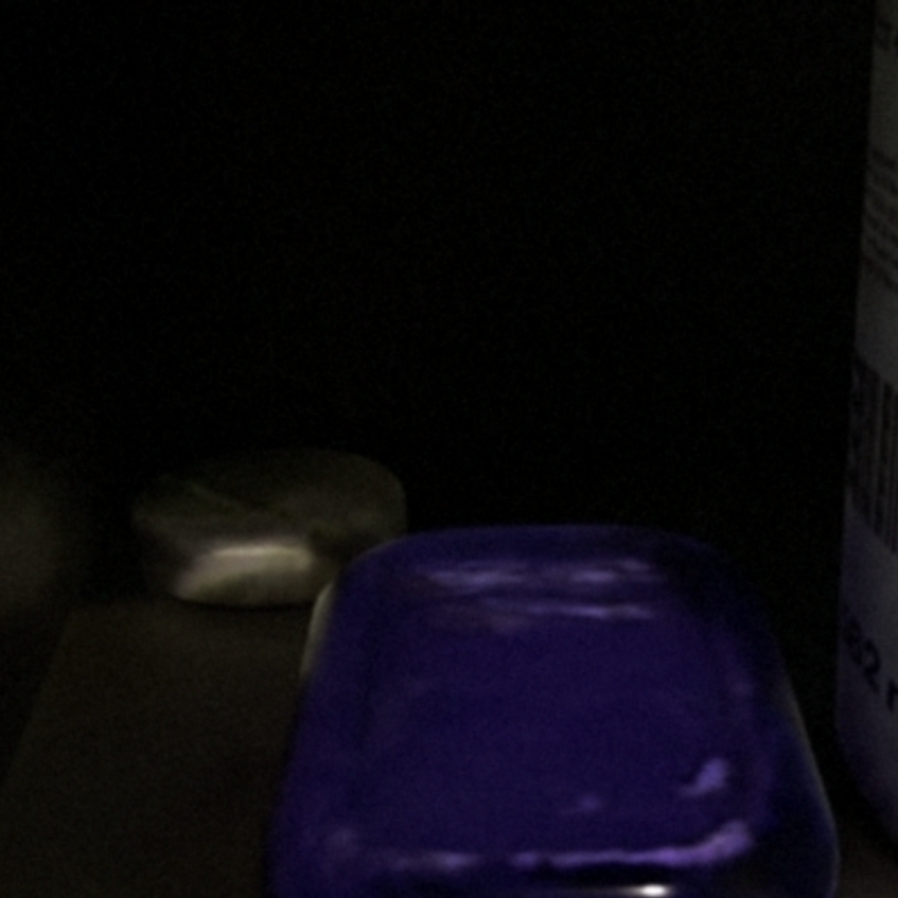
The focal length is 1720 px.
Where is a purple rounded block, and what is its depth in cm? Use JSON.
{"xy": [540, 795], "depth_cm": 20.3}
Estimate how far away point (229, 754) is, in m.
0.25
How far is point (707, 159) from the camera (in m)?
0.35
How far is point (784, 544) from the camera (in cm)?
32.3
